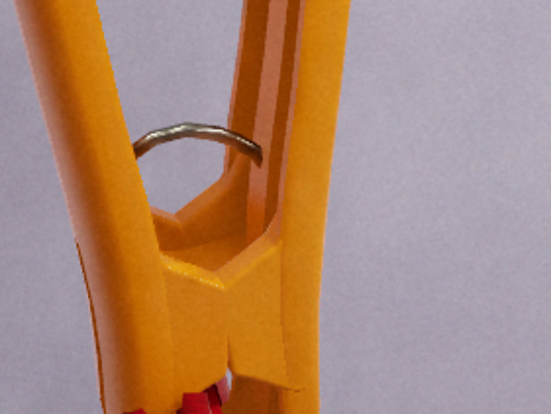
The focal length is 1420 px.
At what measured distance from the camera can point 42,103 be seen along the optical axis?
0.358 feet

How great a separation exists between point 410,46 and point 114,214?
1.420ft

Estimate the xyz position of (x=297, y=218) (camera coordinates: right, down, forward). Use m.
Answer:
(0.002, 0.001, 0.112)

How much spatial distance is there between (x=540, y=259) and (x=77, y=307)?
189mm

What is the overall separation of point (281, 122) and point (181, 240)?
0.02 meters

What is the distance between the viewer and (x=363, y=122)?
53.5 centimetres

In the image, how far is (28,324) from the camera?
51.9 cm

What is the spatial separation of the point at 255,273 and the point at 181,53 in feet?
1.31

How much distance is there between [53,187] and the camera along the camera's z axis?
50.7 cm

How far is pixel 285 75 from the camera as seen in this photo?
0.375 ft

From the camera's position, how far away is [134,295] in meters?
0.11

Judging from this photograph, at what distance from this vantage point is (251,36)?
12.1 centimetres

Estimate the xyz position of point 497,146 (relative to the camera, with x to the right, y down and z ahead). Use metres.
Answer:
(0.086, -0.024, 0.555)

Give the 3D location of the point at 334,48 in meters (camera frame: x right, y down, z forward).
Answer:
(0.004, -0.012, 0.109)

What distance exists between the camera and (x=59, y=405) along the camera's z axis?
53.2 centimetres

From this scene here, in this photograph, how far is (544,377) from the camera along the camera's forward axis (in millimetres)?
594
